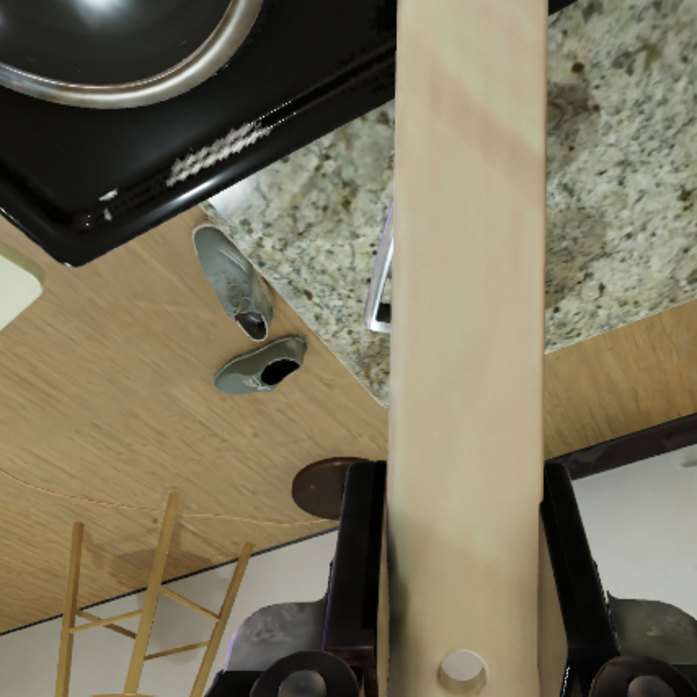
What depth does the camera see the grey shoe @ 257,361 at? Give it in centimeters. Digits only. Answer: 167
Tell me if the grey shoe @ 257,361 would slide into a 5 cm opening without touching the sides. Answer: no
